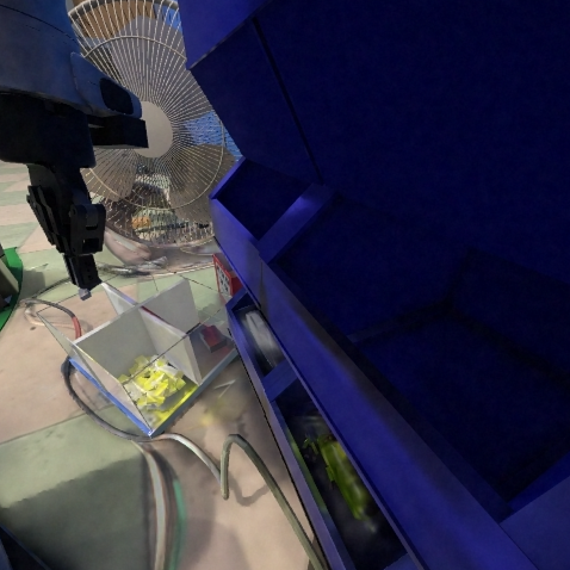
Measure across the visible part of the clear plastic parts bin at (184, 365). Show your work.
Real size ≈ 18.8 cm
Edges: (90, 381), (190, 279)
Apparent size = √((190 − 90)² + (381 − 279)²) = 143 px
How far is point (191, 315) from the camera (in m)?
0.391
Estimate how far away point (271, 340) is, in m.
0.249
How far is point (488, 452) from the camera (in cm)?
14.4
